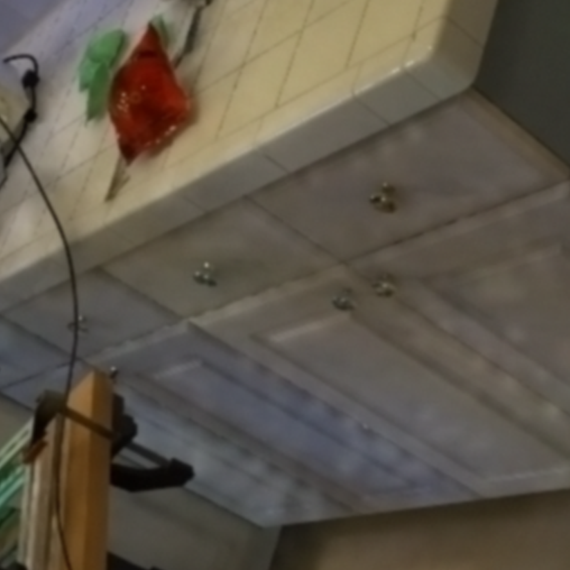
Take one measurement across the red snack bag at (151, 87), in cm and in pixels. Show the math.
Physical size ≈ 9.0 cm
Edge pixels: (107, 108), (176, 76)
Apparent size = √((176 − 107)² + (108 − 76)²) = 76 px
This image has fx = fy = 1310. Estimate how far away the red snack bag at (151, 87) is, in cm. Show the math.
Distance = focal length × physical size / apparent size = 1310 × 9.0 / 76 = 155.1 cm
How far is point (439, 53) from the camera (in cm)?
112.6
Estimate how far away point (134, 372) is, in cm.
199.6
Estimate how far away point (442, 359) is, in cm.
166.9
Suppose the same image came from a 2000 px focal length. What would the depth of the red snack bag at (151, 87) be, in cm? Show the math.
Distance = focal length × physical size / apparent size = 2000 × 9.0 / 76 = 236.8 cm
